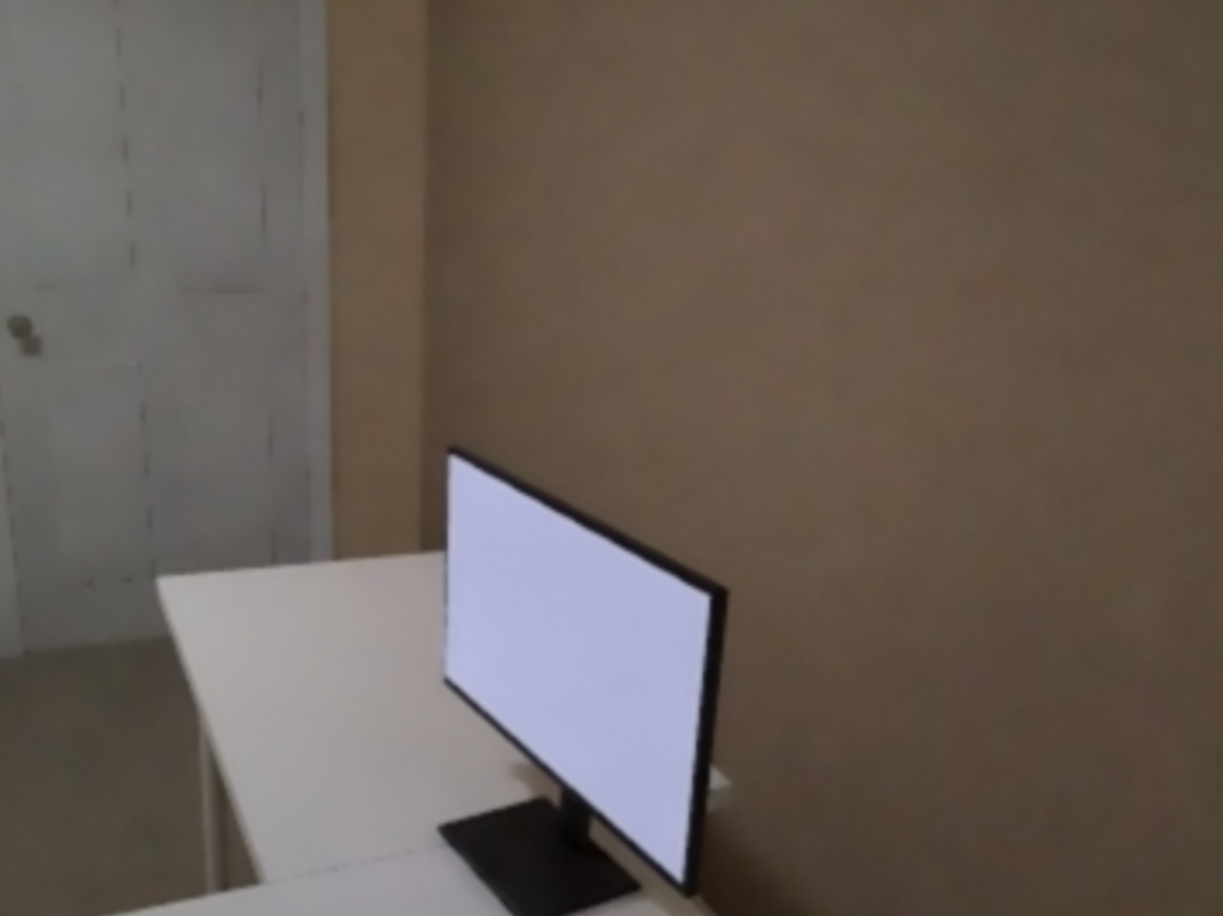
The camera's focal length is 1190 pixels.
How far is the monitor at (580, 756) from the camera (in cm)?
132.2
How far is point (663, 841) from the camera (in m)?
1.162
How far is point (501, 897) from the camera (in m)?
1.294
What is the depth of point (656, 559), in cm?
111.1
